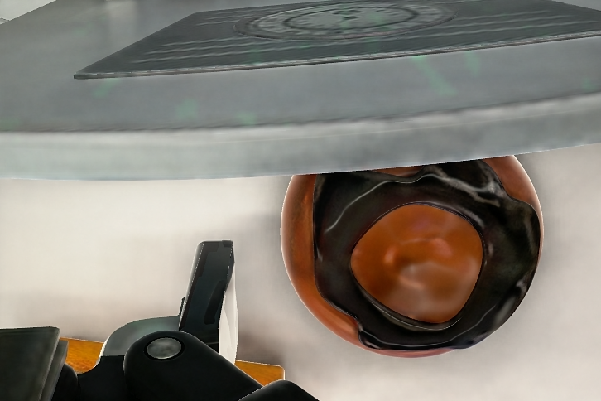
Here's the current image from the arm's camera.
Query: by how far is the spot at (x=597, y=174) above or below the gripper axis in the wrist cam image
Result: About 0.4 inches up.
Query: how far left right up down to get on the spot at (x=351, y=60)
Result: The move is 0.7 inches to the left and 1.6 inches up.
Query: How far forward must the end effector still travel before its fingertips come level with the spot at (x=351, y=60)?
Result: About 0.5 inches along the axis.
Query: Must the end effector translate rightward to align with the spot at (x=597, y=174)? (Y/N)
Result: Y
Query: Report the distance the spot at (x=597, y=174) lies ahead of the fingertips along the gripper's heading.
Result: 0.7 inches in the pointing direction.
